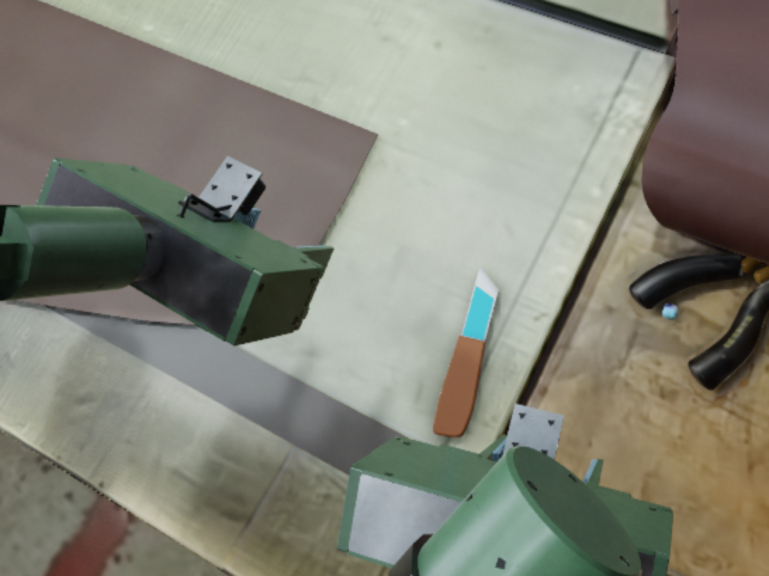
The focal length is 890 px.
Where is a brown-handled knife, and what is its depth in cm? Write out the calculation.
Position in the image: (466, 363)
Opposite edges: (448, 436), (488, 276)
Span in pixels = √((488 − 448)² + (436 − 276)²) = 165 px
Actual span ≈ 13.6 cm
Depth = focal length × actual span / span in pixels = 890 × 13.6 / 165 = 73.4 cm
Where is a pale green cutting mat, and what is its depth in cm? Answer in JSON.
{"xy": [512, 86], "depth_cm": 82.8}
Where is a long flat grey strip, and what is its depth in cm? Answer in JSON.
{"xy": [347, 440], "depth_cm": 73.3}
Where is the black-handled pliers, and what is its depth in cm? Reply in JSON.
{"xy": [727, 358], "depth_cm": 70.2}
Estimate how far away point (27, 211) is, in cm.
40.4
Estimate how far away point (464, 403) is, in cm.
71.9
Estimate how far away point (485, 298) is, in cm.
75.1
